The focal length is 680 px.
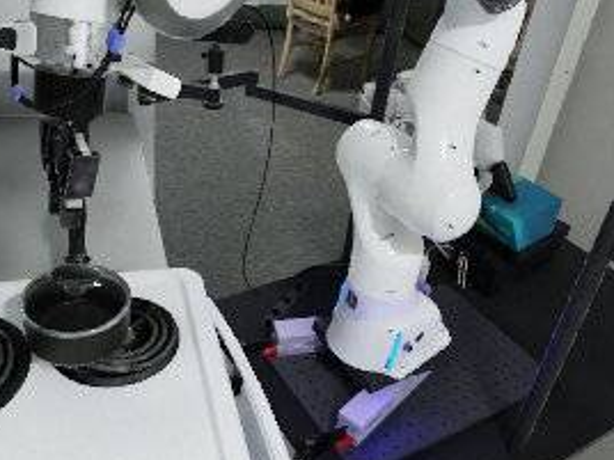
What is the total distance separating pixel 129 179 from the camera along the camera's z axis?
4.482 ft

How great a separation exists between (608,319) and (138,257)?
0.979 m

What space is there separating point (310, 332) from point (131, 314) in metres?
0.327

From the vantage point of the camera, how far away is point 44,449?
838 millimetres

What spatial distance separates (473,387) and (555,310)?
0.347m

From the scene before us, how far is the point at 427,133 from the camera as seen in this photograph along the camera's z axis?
92.6 cm

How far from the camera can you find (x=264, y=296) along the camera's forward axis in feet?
4.550

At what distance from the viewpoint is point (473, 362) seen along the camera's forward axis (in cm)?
128.3

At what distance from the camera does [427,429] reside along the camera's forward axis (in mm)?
1141

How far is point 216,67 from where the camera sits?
113.0 cm

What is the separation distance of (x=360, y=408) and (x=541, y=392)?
10.91 inches

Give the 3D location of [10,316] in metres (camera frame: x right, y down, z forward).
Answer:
(-0.444, 0.129, 1.014)

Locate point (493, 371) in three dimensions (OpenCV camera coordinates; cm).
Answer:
(34.1, 26.0, 127.0)

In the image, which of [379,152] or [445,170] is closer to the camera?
[445,170]

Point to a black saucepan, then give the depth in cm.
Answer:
(108, 339), 93.1 cm

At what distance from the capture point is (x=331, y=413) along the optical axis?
114.4cm
